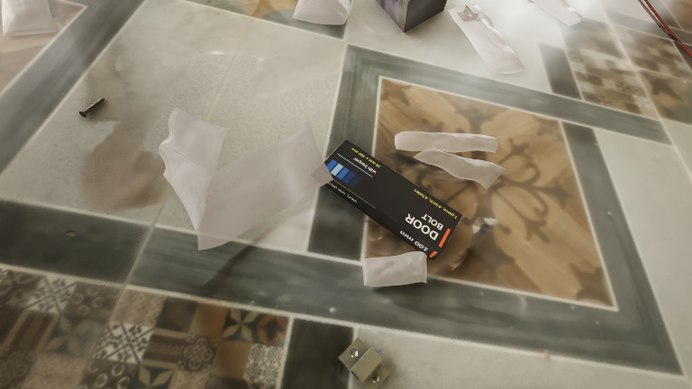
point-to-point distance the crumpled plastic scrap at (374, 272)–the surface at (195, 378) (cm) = 14.8
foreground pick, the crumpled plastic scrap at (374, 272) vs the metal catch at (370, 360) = metal catch
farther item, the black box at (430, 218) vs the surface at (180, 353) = black box at (430, 218)
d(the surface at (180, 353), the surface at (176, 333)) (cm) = 1.4
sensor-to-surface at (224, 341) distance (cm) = 23.7
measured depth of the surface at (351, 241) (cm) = 29.5
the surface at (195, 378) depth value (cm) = 22.3
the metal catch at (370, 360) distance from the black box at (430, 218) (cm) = 13.0
